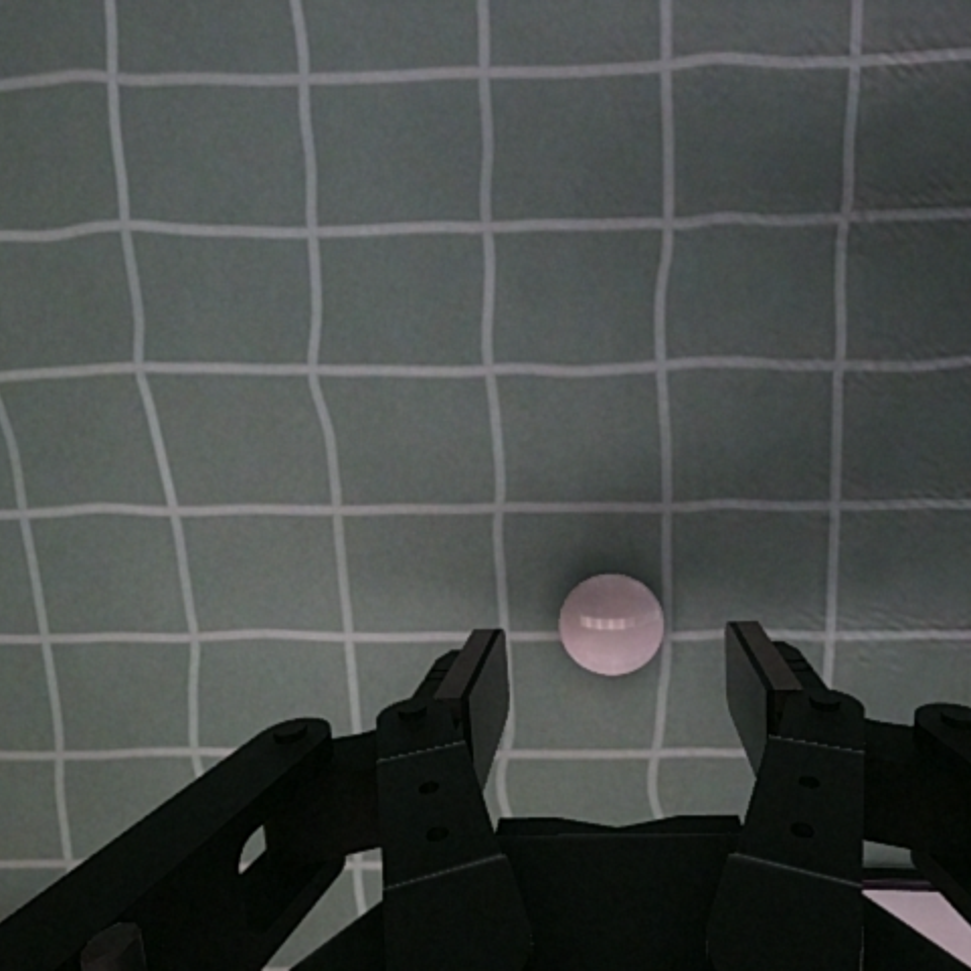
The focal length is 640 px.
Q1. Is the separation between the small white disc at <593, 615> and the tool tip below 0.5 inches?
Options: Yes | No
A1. No

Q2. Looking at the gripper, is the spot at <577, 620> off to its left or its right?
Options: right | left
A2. left

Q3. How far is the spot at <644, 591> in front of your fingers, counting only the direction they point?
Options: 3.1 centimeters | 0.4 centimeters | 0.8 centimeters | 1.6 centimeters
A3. 3.1 centimeters

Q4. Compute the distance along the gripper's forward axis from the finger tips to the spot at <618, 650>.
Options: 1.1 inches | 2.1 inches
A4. 1.1 inches

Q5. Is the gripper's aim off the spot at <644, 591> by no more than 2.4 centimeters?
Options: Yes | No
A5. Yes

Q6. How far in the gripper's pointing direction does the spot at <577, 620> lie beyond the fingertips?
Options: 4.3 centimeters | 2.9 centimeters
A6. 2.9 centimeters

